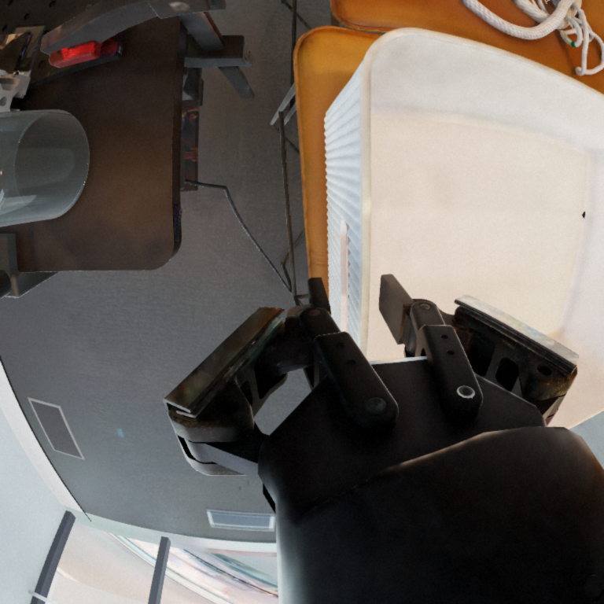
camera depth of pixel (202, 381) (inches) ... 3.2
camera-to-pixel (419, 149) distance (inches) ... 9.8
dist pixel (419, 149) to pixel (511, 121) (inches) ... 4.2
